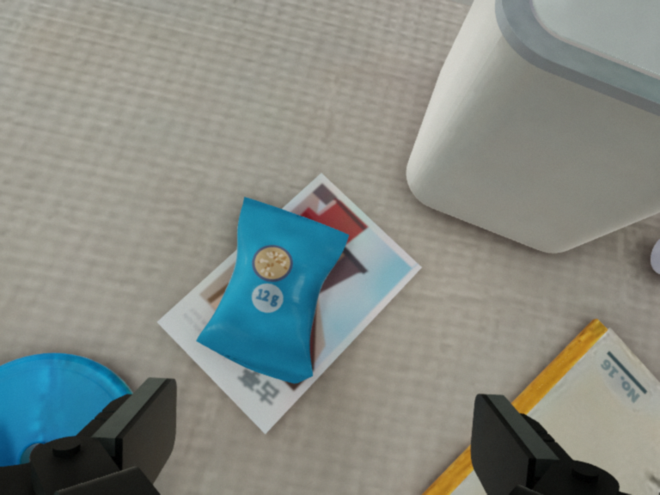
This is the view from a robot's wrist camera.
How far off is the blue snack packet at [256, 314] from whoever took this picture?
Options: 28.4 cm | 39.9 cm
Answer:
28.4 cm
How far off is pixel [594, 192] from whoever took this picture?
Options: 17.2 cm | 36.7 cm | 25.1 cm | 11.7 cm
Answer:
25.1 cm
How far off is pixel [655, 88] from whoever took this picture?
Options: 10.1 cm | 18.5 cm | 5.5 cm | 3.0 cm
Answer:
18.5 cm
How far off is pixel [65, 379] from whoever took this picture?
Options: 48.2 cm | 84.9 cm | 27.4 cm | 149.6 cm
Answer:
27.4 cm
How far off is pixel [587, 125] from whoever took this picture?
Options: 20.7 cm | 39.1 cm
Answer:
20.7 cm
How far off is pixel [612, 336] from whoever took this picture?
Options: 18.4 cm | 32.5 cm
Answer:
32.5 cm
